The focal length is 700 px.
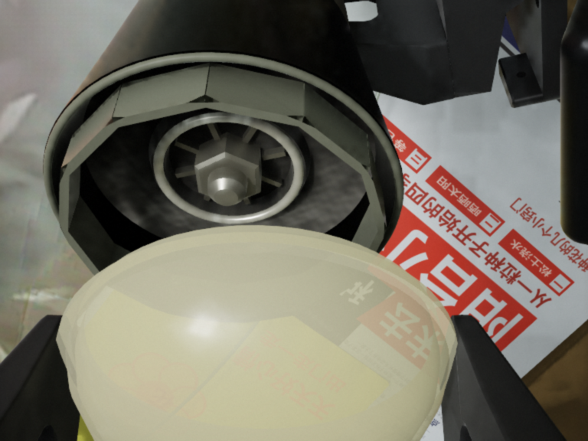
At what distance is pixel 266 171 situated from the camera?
124mm

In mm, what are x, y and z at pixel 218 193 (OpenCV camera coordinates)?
(-12, -4, 114)

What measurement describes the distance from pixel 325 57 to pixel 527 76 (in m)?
0.10

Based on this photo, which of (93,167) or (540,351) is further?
(540,351)

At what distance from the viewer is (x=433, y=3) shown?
0.18 m

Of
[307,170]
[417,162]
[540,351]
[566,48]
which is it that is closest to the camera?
[566,48]

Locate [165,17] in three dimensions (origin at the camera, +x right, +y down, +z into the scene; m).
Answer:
(-0.019, -0.031, 0.105)

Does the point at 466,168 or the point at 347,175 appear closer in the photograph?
the point at 347,175

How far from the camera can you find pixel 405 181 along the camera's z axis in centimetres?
35.9

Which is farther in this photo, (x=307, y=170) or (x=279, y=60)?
(x=307, y=170)

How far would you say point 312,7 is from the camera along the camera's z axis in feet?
0.38

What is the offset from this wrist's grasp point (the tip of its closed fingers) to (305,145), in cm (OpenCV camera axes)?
(0.7, -3.0, 1.2)

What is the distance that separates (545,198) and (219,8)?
0.29m

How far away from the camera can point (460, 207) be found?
0.36 metres

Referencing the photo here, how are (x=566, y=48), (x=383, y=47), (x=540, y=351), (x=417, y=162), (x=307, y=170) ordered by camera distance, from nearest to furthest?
(x=566, y=48) → (x=307, y=170) → (x=383, y=47) → (x=417, y=162) → (x=540, y=351)

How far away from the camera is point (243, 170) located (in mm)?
116

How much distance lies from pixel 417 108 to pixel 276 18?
25.1 cm

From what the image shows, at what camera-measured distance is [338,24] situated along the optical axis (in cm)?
12.0

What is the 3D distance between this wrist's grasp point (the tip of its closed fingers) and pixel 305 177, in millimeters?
30

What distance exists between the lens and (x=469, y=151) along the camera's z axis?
353 mm

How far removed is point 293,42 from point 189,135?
0.03 meters

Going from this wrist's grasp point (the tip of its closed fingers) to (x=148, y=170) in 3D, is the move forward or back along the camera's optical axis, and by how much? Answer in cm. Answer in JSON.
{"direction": "forward", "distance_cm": 1.7}

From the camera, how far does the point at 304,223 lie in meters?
0.13

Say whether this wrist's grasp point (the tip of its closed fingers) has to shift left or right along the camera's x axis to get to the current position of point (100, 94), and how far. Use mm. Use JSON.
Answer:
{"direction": "left", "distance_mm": 26}

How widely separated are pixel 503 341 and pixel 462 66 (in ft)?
0.83

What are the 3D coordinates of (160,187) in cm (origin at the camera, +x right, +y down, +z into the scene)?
(-2.3, -0.6, 12.2)

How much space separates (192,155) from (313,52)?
3.1 centimetres
